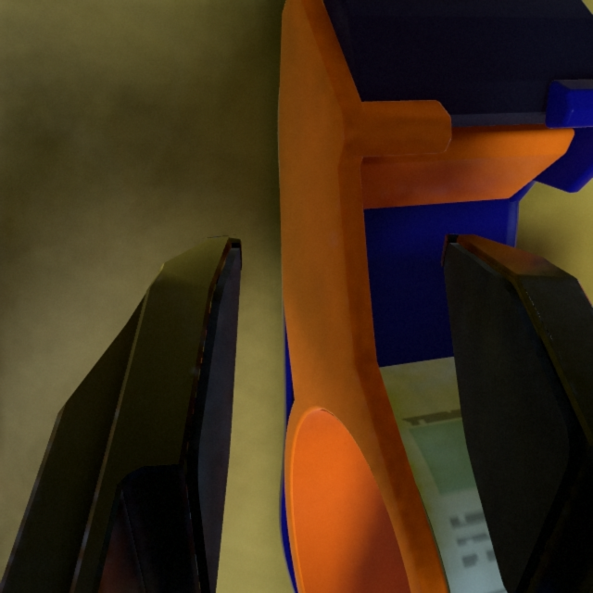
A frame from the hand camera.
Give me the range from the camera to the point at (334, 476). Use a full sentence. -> The camera sees the point at (334, 476) at a depth of 0.165 meters.
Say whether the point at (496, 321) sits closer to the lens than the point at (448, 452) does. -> Yep
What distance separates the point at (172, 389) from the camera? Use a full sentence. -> From where the picture was taken, the point at (172, 389) is about 0.066 meters away.
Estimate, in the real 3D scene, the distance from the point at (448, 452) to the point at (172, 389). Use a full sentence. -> From the point at (448, 452) to the point at (172, 389) it is 0.059 meters.
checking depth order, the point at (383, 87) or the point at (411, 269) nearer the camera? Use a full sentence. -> Between the point at (383, 87) and the point at (411, 269), the one more in the foreground is the point at (383, 87).
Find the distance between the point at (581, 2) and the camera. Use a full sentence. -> The point at (581, 2) has a depth from the camera of 0.129 meters.
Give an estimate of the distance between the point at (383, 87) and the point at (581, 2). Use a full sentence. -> The distance from the point at (383, 87) to the point at (581, 2) is 0.047 meters.
